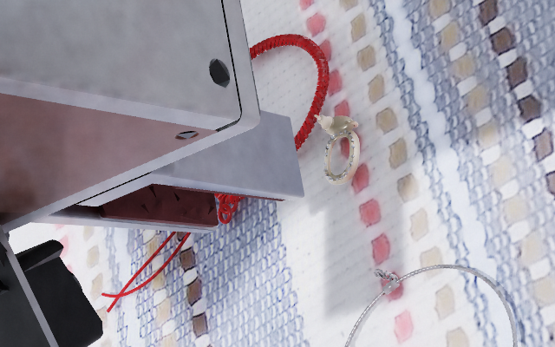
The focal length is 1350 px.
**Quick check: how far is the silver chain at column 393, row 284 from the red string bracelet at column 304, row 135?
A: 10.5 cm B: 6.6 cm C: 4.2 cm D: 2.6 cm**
B

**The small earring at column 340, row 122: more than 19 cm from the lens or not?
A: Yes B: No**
A

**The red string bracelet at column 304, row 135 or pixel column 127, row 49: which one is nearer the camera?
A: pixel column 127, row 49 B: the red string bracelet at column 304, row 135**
A

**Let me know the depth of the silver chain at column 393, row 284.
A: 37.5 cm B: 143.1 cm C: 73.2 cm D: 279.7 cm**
A

